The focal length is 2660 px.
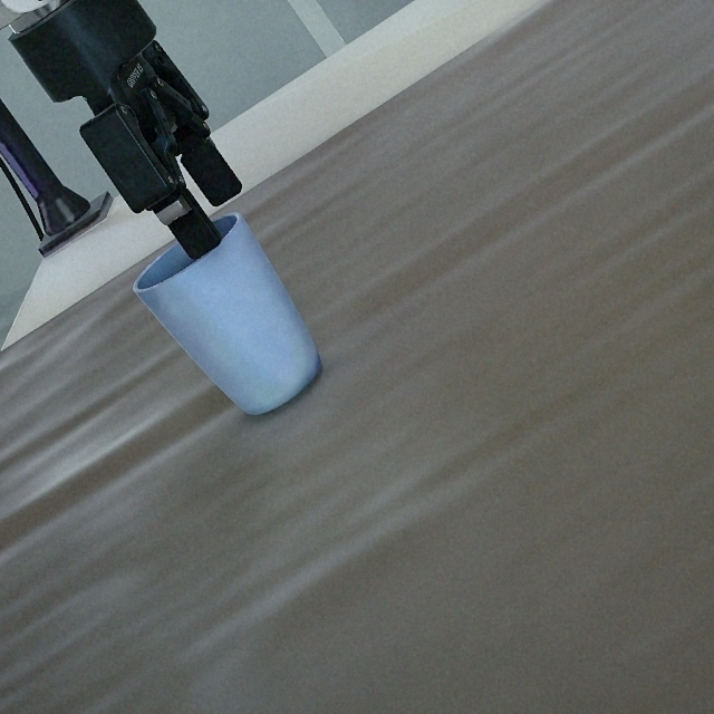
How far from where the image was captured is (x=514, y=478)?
1272mm

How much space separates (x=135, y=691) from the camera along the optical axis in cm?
133.8

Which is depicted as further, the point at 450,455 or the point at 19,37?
the point at 19,37

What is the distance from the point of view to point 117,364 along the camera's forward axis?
6.330ft

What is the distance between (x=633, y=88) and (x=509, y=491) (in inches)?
20.86

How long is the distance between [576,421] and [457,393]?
14.9cm

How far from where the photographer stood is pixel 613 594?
1.097 meters

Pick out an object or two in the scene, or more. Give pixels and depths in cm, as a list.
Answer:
- blue cup (234, 316): 156.7 cm

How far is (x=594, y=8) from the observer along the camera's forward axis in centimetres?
197.2

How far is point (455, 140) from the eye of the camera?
188.9 centimetres

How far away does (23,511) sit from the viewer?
174.6 centimetres

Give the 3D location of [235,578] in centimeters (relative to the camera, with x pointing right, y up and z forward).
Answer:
(-6.3, -11.6, 138.9)

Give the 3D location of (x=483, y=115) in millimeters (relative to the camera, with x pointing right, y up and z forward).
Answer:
(90, 172, 1900)

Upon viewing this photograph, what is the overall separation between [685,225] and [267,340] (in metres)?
0.278

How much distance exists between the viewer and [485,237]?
5.383ft

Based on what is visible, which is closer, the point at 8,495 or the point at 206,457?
the point at 206,457

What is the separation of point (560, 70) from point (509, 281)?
0.378 meters

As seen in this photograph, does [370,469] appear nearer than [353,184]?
Yes
